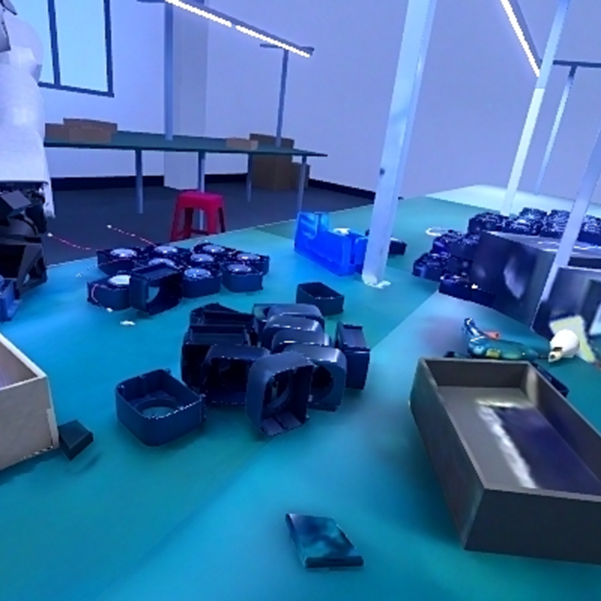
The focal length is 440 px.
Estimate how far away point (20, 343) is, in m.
0.564
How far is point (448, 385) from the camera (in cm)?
55.5
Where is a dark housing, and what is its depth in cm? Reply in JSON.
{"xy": [137, 389], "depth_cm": 47.6}
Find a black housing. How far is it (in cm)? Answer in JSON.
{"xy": [169, 295], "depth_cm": 74.3}
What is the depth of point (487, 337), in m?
0.733
